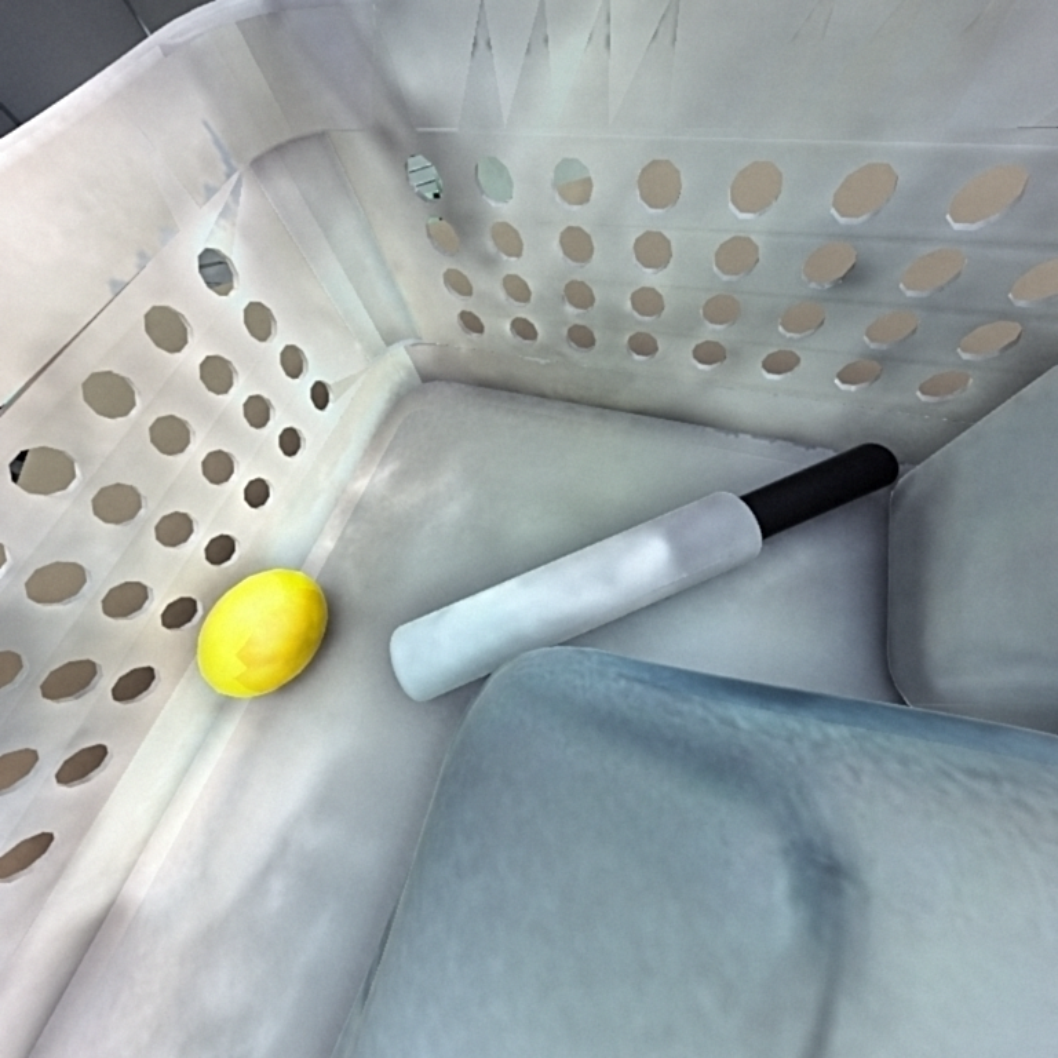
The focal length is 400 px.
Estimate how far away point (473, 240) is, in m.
0.08
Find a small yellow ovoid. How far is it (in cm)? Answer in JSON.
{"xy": [237, 646], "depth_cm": 7.0}
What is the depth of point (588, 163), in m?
0.06
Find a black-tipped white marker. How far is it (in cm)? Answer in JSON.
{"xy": [712, 532], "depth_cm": 7.4}
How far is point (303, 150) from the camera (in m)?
0.07
